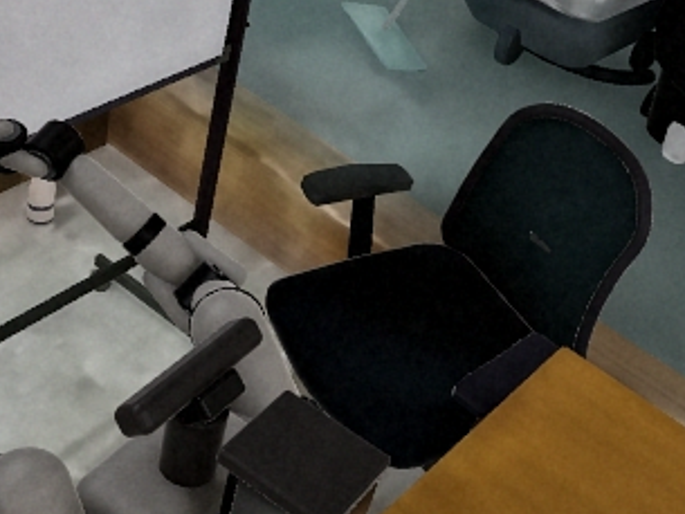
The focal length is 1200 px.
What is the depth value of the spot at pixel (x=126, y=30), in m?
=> Roughly 2.06 m.
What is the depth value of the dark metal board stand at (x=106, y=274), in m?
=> Roughly 2.45 m.
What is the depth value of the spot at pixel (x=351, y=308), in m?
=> Roughly 2.43 m.
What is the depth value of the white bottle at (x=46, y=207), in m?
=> Roughly 3.08 m.
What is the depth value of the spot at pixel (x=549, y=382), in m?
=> Roughly 1.97 m.
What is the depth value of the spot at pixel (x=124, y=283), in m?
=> Roughly 2.90 m.
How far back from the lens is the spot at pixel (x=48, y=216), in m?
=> Roughly 3.11 m.
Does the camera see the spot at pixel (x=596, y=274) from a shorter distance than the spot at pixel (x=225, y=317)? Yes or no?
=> No.
